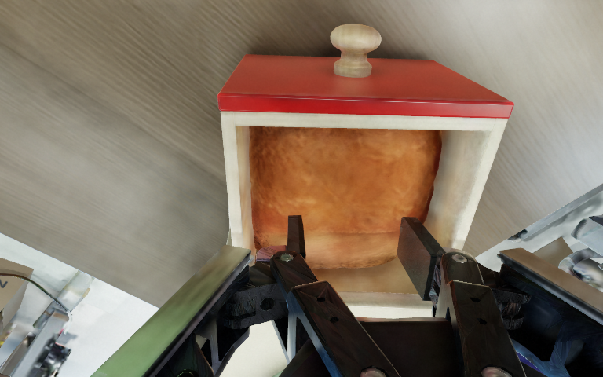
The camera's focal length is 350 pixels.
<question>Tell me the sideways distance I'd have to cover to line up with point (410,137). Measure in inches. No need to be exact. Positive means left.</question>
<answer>-1</answer>
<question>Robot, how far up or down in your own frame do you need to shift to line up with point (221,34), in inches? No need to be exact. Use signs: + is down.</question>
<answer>-4</answer>
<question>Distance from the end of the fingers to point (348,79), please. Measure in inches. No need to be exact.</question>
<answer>3</answer>
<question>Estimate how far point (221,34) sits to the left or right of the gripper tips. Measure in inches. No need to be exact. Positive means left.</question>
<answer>3</answer>
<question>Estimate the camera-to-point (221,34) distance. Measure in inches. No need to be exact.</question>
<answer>8</answer>
